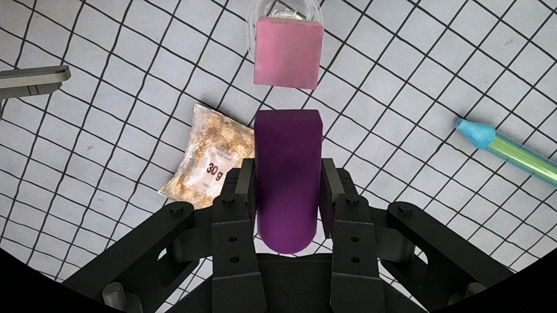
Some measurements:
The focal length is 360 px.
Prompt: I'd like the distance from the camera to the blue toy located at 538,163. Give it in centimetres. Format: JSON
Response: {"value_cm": 46.8}

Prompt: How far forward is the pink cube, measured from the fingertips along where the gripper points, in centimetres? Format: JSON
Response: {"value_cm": 4.3}

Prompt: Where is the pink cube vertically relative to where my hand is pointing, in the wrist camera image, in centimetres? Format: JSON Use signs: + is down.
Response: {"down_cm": -5.8}

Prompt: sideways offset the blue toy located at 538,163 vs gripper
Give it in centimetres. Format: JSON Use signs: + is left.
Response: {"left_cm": -33.3}

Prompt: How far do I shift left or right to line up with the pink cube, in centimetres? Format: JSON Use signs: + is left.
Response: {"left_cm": -0.5}

